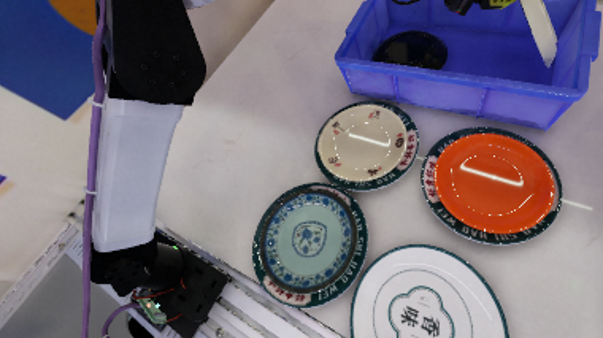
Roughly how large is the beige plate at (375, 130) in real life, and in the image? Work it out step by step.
Real span ≈ 15.2 cm
Endpoints: (319, 143), (407, 143)
Apparent span = 407 - 319 = 88 px
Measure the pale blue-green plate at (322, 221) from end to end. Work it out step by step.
Real span ≈ 15.0 cm
Endpoints: (309, 188), (309, 293)
Apparent span = 293 - 188 = 105 px
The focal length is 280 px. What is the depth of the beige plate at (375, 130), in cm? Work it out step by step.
Distance from the camera = focal length * real span / apparent span = 280 * 15.2 / 88 = 48.4 cm
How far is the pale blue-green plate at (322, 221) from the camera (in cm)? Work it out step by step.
Distance from the camera = focal length * real span / apparent span = 280 * 15.0 / 105 = 40.0 cm
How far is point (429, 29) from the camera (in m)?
0.598
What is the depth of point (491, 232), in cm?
35.3
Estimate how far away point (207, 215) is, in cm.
50.0
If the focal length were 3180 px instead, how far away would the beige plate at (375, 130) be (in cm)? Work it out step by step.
Distance from the camera = focal length * real span / apparent span = 3180 * 15.2 / 88 = 549.3 cm
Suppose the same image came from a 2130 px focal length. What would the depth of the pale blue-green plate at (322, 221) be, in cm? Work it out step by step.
Distance from the camera = focal length * real span / apparent span = 2130 * 15.0 / 105 = 304.3 cm
